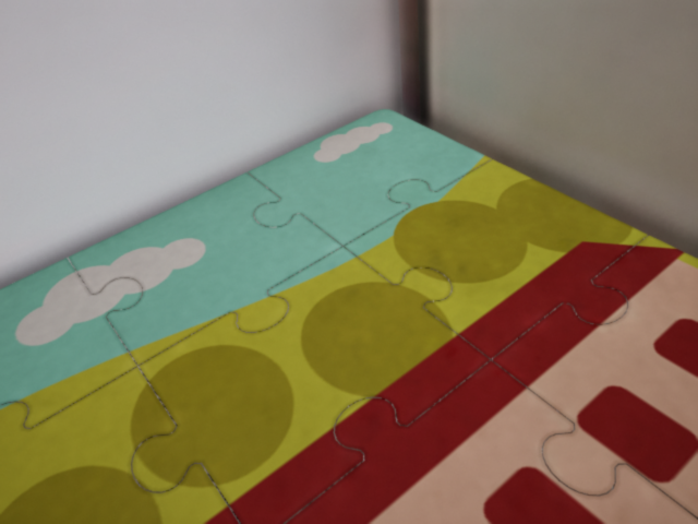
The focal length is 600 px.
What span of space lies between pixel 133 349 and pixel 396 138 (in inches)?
3.79

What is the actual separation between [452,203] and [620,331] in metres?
0.052

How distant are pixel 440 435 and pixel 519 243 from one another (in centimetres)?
5.3

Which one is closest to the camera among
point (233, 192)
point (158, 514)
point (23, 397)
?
point (158, 514)

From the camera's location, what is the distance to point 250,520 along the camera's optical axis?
9.2 cm

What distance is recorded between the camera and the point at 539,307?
0.120 meters

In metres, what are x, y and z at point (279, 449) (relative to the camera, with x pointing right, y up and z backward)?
(-0.012, -0.032, -0.101)

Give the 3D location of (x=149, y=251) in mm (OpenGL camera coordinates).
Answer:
(-49, 3, -146)

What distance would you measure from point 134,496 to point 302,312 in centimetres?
4.7

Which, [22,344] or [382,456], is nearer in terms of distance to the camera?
[382,456]

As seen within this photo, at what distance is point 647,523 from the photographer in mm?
86

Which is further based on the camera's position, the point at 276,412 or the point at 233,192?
the point at 233,192

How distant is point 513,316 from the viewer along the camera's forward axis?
11.9cm

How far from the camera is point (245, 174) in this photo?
169 mm

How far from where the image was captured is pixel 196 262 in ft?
0.464

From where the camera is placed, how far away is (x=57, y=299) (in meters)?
0.136

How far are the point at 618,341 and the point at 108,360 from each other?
0.326ft

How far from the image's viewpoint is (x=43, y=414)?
0.367 feet

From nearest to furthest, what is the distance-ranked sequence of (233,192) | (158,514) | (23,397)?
(158,514) < (23,397) < (233,192)

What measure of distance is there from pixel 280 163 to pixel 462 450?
102 millimetres

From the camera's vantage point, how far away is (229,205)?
0.518 ft

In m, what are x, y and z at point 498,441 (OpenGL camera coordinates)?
(0.025, -0.030, -0.098)
